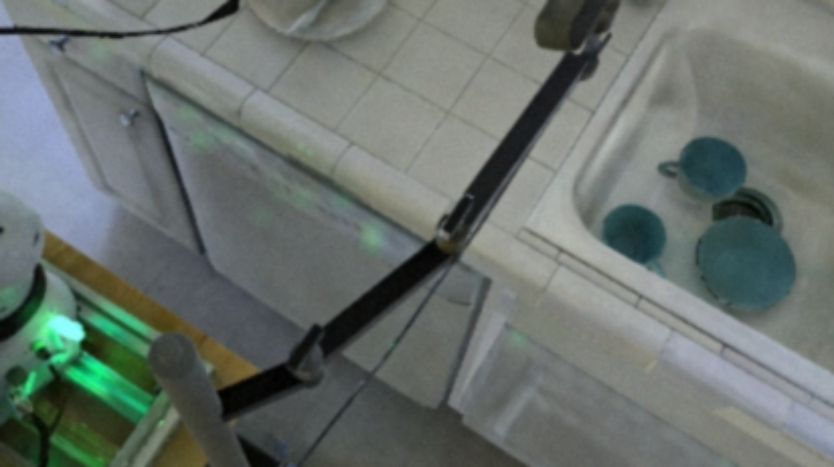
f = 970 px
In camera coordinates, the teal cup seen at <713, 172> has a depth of 1.49m.
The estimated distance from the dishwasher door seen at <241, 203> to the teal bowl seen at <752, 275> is 0.80m.
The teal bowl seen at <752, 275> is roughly 0.14m across.
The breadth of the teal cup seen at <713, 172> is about 0.11m.
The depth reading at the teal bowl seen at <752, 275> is 1.42m.
